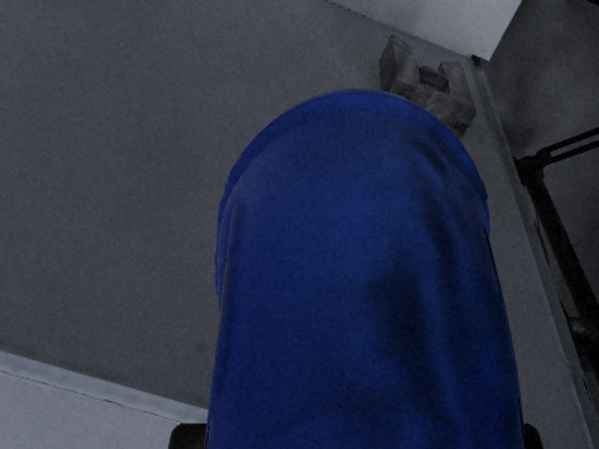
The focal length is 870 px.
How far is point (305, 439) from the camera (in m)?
0.102
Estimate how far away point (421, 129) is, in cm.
15.4
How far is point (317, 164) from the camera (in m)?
0.138
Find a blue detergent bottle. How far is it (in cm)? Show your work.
Location: (400, 307)
Opposite edges: (217, 328), (510, 328)
Size in pixels = 510 − 217 = 293 px
Actual size ≈ 4.2 cm
Depth = focal length × actual size ÷ size in pixels = 870 × 4.2 ÷ 293 = 12.5 cm
